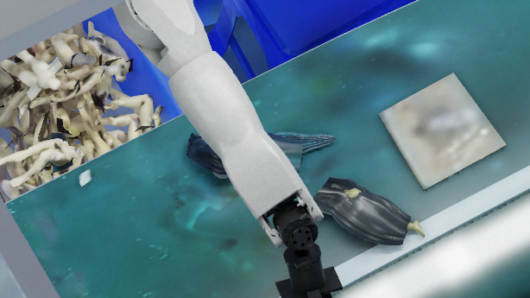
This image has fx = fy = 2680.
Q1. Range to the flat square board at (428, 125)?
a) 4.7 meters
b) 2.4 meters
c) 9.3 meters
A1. a)

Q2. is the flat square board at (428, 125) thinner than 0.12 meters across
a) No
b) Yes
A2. a)

